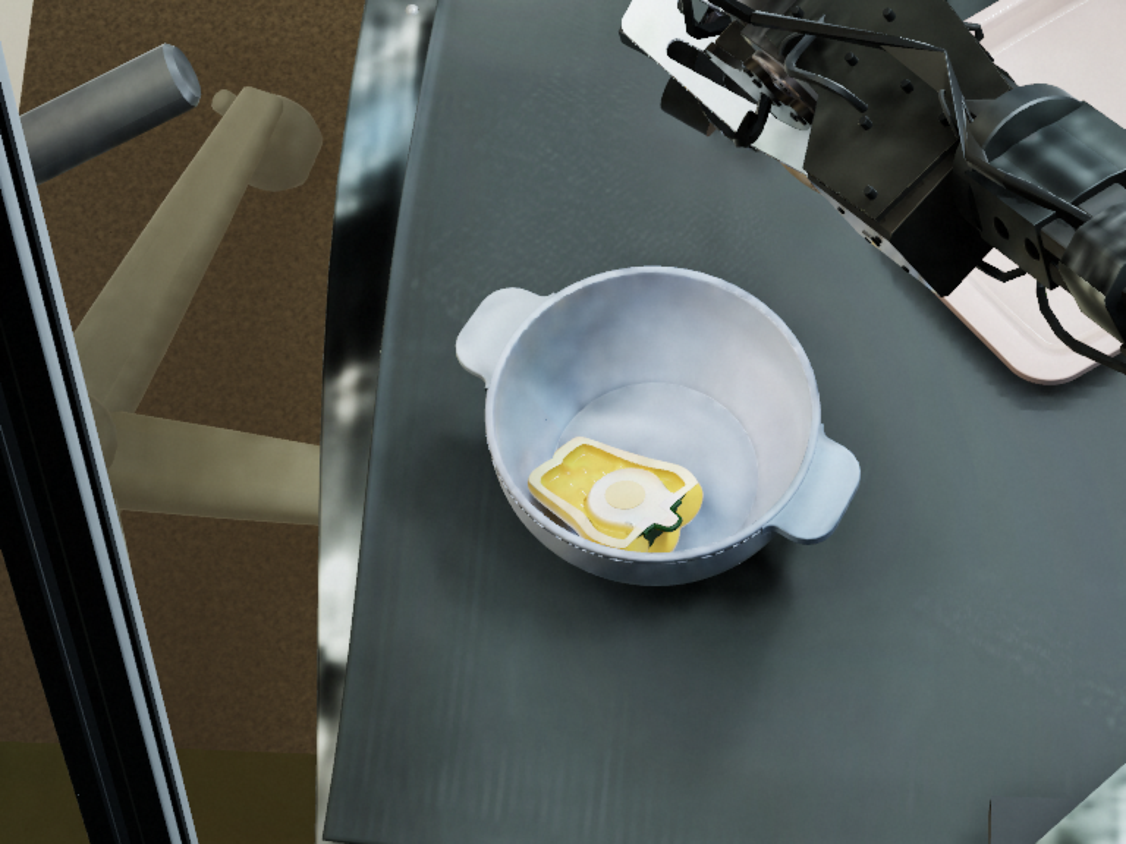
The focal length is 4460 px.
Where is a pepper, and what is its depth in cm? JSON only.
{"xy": [598, 498], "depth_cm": 162.3}
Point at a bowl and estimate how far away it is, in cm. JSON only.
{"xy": [559, 381], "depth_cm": 165.7}
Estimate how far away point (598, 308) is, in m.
1.647
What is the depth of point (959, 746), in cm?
160.4
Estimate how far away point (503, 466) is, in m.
1.599
